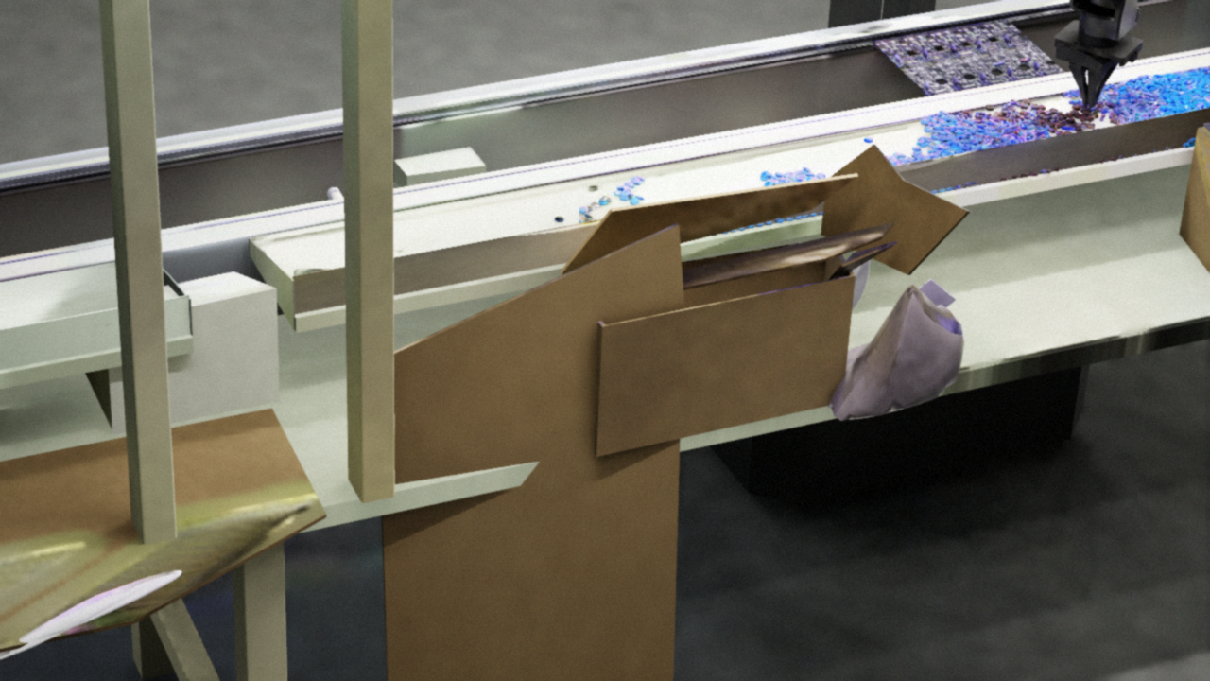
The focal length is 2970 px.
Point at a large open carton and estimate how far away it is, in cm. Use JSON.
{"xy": [757, 349], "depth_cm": 353.9}
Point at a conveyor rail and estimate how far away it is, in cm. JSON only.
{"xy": [458, 186], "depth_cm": 379.5}
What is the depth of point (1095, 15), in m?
3.885
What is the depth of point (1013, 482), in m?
4.673
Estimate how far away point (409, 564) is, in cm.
352.6
